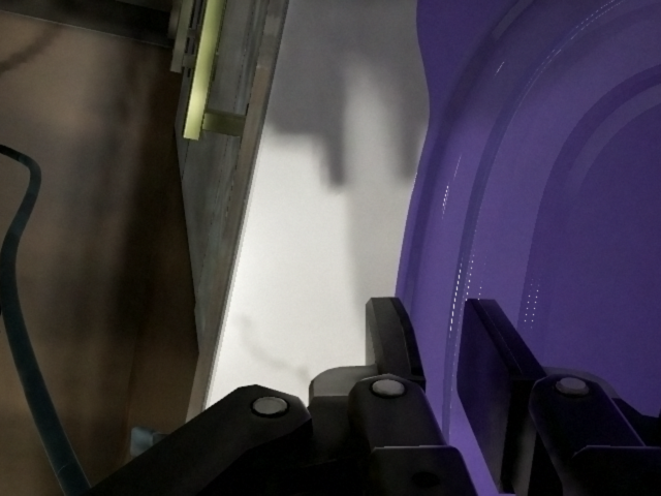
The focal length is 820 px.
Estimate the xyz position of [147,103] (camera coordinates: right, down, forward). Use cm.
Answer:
(-24.5, -19.2, 109.8)

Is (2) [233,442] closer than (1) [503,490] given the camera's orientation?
Yes

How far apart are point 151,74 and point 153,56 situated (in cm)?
2.4

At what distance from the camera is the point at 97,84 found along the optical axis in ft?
3.53

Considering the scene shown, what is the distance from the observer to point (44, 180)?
1104 millimetres

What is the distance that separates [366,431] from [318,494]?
13mm

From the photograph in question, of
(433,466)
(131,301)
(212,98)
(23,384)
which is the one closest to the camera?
(433,466)

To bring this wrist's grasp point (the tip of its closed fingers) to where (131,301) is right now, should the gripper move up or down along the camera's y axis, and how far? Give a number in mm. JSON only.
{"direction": "down", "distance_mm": 57}

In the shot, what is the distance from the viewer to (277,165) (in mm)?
219

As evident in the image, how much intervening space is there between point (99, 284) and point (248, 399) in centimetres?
109.3

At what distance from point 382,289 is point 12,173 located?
0.97 metres

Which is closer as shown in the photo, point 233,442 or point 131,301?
point 233,442

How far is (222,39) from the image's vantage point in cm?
59.7

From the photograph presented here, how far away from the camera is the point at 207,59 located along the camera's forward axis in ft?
1.14

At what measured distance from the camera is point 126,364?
1.21m

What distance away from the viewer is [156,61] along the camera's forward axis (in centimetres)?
108.2

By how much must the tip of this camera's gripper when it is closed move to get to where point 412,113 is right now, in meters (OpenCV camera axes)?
(0.002, -0.055, 0.051)

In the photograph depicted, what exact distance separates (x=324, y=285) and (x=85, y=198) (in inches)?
37.53

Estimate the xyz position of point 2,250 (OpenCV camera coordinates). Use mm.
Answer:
(-180, 1, 451)

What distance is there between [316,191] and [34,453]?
1145mm

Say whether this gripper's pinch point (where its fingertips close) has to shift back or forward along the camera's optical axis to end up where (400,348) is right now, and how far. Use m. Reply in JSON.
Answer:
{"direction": "back", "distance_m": 0.028}

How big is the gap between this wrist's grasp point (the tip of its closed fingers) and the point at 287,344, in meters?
0.07

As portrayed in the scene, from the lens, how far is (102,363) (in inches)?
47.45

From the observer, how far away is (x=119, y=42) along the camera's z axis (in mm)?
1066

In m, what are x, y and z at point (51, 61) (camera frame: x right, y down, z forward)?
(-0.359, -0.240, 1.057)

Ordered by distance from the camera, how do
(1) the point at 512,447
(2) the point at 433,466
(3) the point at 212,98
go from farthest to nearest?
(3) the point at 212,98, (1) the point at 512,447, (2) the point at 433,466

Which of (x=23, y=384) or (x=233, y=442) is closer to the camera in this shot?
(x=233, y=442)
